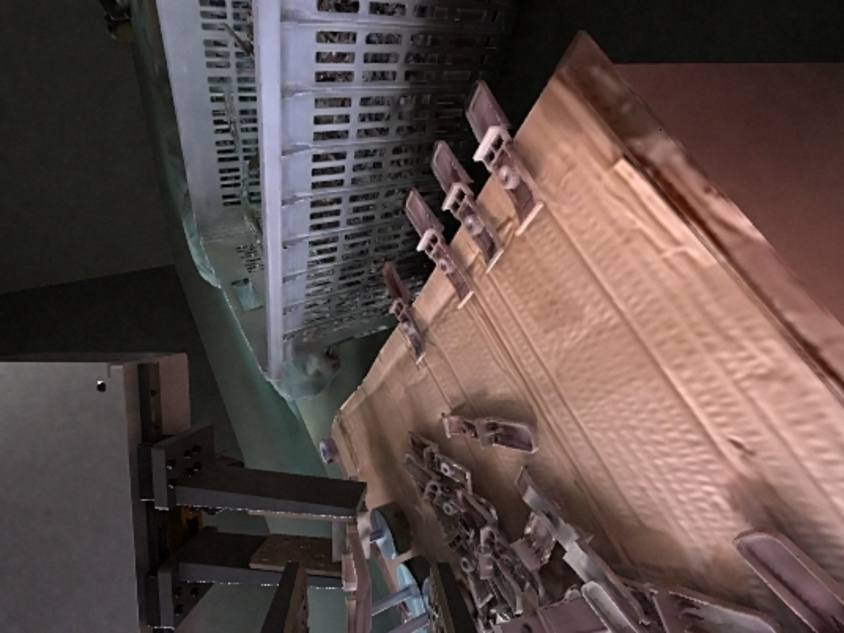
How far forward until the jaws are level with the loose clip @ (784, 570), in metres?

around 0.03 m

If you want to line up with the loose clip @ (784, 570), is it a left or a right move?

right

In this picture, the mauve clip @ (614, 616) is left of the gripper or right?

right

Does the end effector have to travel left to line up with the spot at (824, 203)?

no

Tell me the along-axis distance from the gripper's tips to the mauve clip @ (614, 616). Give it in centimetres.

around 9 cm

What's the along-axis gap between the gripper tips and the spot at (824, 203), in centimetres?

around 8 cm

